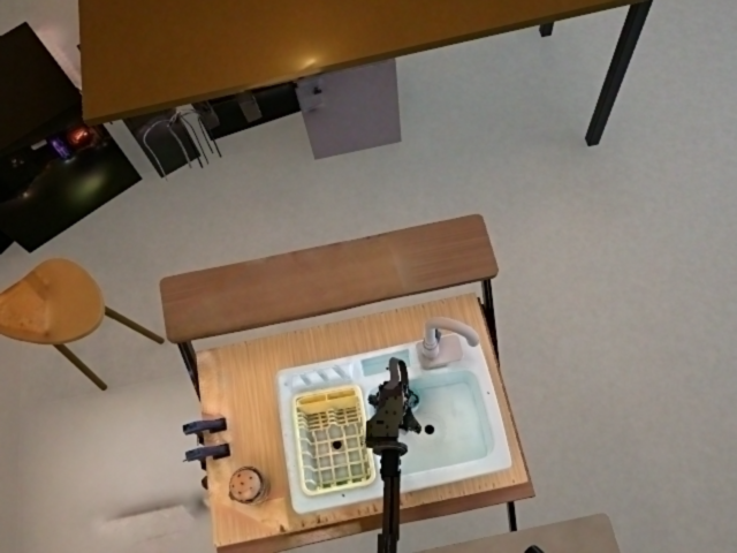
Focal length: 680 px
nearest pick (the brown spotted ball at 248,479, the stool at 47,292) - The brown spotted ball
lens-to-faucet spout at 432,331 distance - 115 centimetres
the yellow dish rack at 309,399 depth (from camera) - 126 centimetres
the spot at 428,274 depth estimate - 133 centimetres
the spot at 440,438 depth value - 127 centimetres
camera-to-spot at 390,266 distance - 135 centimetres
